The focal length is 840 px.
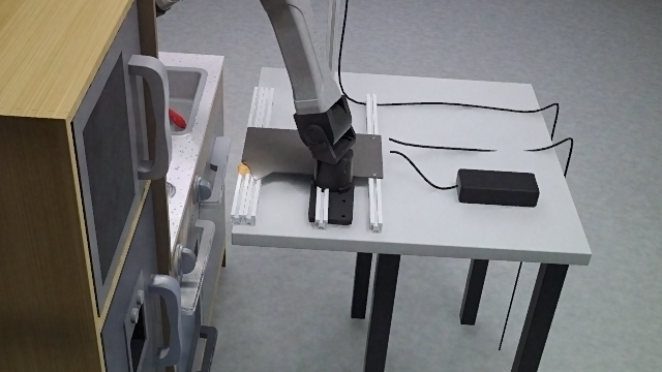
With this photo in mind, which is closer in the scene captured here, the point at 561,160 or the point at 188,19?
the point at 561,160

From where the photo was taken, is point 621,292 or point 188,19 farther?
point 188,19

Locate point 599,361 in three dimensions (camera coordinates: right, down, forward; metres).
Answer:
(0.636, 0.416, 2.003)

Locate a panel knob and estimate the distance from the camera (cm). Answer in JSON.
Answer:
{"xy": [205, 194], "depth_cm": 154.2}

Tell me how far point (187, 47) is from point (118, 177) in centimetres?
227.1

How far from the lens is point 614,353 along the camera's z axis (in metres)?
2.025

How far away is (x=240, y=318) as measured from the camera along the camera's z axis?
6.706 ft

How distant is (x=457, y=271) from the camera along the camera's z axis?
2.234 metres

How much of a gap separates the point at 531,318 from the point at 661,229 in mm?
1183

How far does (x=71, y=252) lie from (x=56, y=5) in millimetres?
294

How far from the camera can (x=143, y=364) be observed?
47.65 inches

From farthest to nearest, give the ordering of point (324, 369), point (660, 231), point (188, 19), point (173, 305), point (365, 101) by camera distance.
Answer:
point (188, 19) → point (660, 231) → point (324, 369) → point (365, 101) → point (173, 305)

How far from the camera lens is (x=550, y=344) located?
2037 millimetres

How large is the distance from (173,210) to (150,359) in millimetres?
255

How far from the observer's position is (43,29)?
91.0cm

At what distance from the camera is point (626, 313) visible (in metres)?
2.141

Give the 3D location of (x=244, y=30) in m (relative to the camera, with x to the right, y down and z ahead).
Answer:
(-0.340, -0.612, 3.322)

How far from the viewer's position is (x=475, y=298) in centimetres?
201.9
